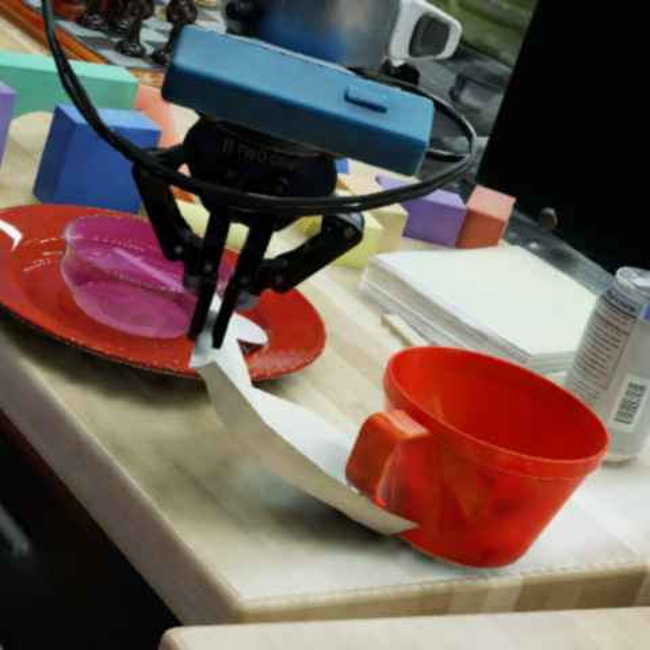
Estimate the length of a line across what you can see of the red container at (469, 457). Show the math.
Real span ≈ 12.4 cm
Edge pixels: (371, 415), (567, 499)
Span in pixels = √((567 - 371)² + (499 - 415)²) = 213 px
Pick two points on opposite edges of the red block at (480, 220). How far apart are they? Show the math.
Real span ≈ 3.5 cm
Edge pixels: (464, 215), (504, 228)
Span in pixels = √((504 - 464)² + (228 - 215)²) = 42 px
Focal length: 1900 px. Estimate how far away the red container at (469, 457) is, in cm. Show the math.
Distance from the camera = focal length · real span / span in pixels = 1900 · 12.4 / 213 = 110.6 cm
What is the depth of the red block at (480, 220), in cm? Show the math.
Distance from the camera = focal length · real span / span in pixels = 1900 · 3.5 / 42 = 158.3 cm
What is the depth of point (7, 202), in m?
1.43
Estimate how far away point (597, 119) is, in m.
2.17
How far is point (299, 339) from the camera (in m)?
1.28
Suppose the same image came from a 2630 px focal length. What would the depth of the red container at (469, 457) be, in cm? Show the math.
Distance from the camera = focal length · real span / span in pixels = 2630 · 12.4 / 213 = 153.1 cm
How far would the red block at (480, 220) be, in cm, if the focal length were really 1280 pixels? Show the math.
Distance from the camera = focal length · real span / span in pixels = 1280 · 3.5 / 42 = 106.7 cm
